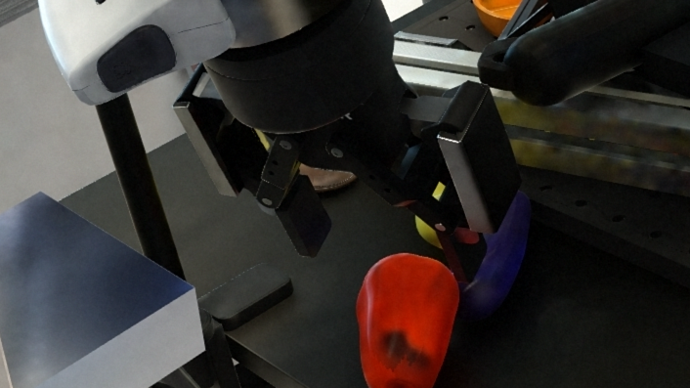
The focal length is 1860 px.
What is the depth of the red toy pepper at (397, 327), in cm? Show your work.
Physical size: about 4.4 cm
Opposite edges: (357, 317), (449, 340)
Size in pixels = sqrt((449 - 357)^2 + (340 - 317)^2) = 95 px
Depth = focal length * physical size / size in pixels = 1860 * 4.4 / 95 = 86.1 cm
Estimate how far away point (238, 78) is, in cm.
72.1
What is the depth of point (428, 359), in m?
0.822
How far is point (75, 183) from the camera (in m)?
1.374
